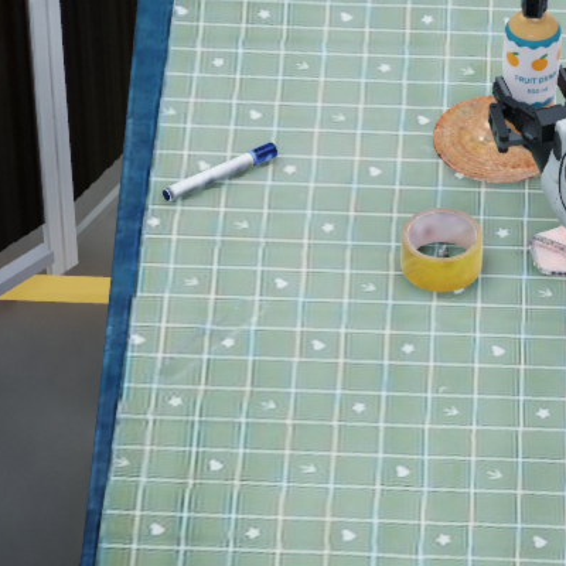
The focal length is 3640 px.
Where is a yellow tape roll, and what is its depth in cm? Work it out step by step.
Pixel: (446, 272)
Endpoints: (402, 249), (482, 249)
Size in pixels = 482 − 402 = 80 px
Actual size ≈ 8.9 cm
Depth = focal length × actual size / size in pixels = 3640 × 8.9 / 80 = 404.9 cm
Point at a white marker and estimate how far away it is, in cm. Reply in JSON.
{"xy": [187, 187], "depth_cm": 419.1}
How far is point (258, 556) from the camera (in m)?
3.785
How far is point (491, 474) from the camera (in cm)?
386.8
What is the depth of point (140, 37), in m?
4.415
